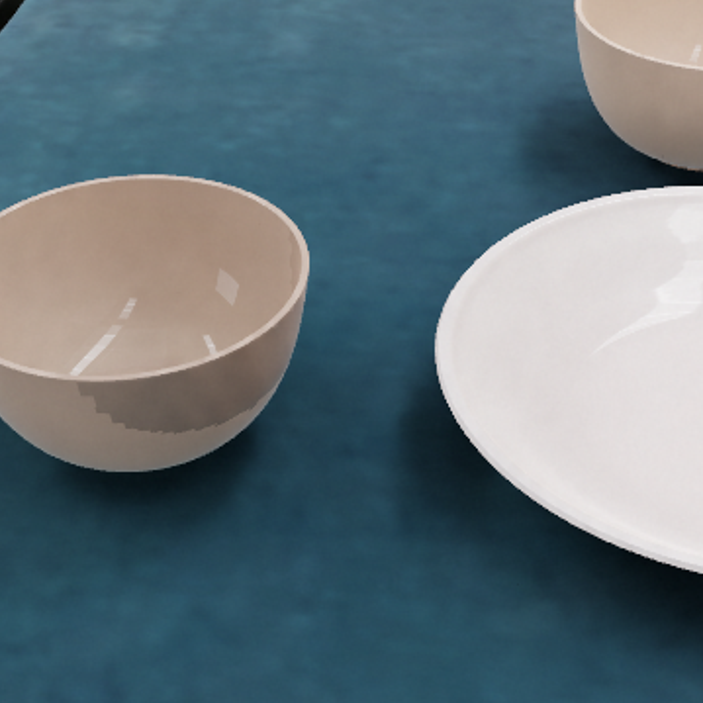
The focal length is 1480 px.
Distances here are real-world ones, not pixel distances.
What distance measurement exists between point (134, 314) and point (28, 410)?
0.317 feet

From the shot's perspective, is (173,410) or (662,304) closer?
(173,410)

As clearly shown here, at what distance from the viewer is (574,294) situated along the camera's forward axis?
0.53 metres

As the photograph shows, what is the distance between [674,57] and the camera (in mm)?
674

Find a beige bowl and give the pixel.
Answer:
[192, 343]

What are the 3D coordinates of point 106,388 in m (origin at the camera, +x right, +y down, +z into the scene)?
(-0.071, 0.011, 0.423)

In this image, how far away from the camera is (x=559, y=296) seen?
527 millimetres

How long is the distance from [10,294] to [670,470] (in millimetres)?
227

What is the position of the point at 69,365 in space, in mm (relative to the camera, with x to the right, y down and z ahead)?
(-99, 5, 515)

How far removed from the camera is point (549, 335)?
1.694 ft

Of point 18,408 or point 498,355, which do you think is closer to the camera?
point 18,408

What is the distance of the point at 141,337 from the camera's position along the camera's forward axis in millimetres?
526

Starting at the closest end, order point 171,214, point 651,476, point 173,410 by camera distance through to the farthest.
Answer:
point 173,410 → point 651,476 → point 171,214

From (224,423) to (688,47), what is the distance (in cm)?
33.2

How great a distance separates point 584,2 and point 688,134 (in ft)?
0.26

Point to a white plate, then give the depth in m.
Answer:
(682, 316), 0.535 m

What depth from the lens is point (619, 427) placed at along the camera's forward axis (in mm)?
486

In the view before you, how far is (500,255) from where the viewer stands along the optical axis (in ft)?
1.71

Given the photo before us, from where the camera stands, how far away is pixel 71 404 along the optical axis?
42.9 cm
